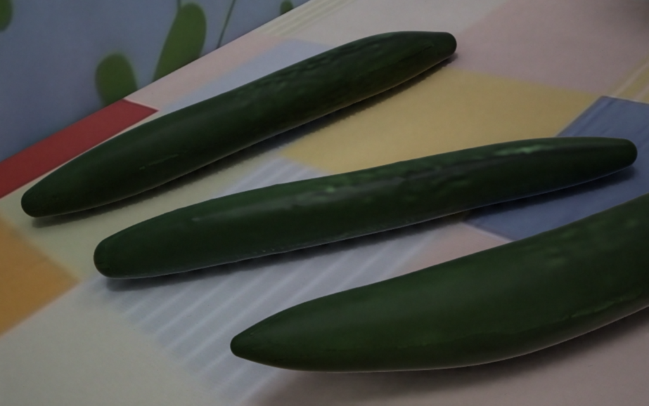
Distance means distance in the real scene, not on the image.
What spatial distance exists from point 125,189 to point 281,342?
0.21m

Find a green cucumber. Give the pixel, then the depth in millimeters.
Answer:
(445,313), 244 millimeters

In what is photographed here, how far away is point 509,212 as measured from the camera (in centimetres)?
34.0

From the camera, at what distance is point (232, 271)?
1.147 ft

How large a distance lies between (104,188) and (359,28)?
0.28 metres

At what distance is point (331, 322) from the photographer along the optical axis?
0.812ft

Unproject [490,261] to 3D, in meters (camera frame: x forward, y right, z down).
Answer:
(0.253, 0.061, 0.021)

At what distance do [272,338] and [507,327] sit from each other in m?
0.08

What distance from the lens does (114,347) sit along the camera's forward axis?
0.32m

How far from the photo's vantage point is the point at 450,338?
24.4 cm

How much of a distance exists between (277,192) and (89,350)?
0.12 metres

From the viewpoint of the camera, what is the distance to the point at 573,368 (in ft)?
0.84

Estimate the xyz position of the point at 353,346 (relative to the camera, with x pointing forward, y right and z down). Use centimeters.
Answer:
(24.6, 1.1, 5.1)

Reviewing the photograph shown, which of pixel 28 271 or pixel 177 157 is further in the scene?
pixel 177 157

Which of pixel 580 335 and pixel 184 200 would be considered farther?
pixel 184 200

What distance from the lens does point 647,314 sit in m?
0.27

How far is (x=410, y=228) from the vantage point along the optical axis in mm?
347
